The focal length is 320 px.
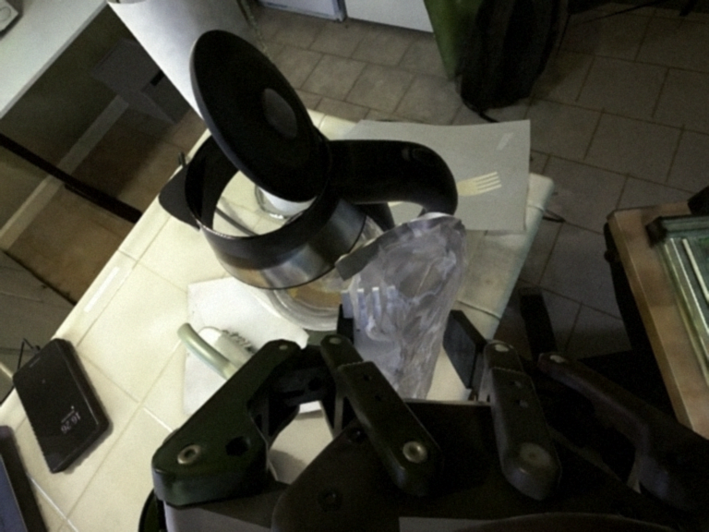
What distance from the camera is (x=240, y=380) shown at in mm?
95

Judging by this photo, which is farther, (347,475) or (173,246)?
(173,246)

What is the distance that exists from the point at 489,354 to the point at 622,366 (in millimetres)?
714

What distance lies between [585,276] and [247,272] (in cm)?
140.6

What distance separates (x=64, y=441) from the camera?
41.8 centimetres

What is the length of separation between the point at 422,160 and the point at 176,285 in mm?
425

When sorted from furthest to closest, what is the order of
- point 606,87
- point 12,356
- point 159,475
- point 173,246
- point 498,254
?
point 606,87 → point 12,356 → point 173,246 → point 498,254 → point 159,475

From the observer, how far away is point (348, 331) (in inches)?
5.34

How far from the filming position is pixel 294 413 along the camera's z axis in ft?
0.38

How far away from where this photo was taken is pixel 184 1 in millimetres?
242

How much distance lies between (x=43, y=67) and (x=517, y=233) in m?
1.67

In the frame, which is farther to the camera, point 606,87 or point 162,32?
point 606,87

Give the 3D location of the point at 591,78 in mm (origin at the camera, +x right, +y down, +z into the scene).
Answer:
(1131, -893, 1546)

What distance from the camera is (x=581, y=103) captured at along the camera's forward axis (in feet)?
4.96

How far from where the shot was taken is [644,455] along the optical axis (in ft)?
0.26

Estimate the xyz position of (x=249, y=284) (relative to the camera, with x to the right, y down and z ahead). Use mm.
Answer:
(-80, 14, 247)

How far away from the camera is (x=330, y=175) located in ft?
0.68

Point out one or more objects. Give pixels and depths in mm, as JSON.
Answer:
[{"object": "glass electric kettle", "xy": [308, 189], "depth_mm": 188}, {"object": "black smartphone", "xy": [47, 376], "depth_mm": 455}, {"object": "disposable fork", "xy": [465, 188], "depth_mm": 438}, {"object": "backpack", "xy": [518, 39], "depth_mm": 1257}]
